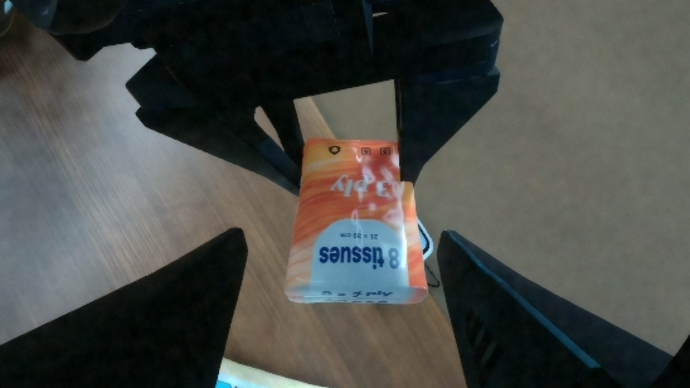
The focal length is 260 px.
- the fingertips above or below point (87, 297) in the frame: above
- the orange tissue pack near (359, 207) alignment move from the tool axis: 0.7 cm to the right, 1.1 cm up
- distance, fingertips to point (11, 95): 35.8 cm
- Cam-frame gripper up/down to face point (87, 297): down
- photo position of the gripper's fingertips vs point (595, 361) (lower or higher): higher
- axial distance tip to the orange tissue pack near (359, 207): 1.0 cm
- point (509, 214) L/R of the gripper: right
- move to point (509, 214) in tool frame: 24.0 cm to the right, 17.4 cm down, 23.0 cm forward
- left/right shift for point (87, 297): 21.5 cm to the left
